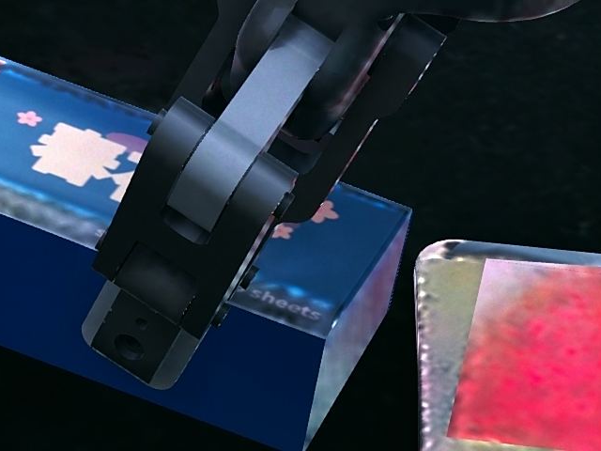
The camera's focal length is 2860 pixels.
The point at (495, 210) appears at a camera distance of 720mm.
Of the point at (433, 78) and the point at (371, 262), the one farther from the camera is the point at (433, 78).
The estimated depth of the point at (316, 437) from the camera is 655mm.
In this image, the depth of the point at (80, 344) is roughly 585mm.
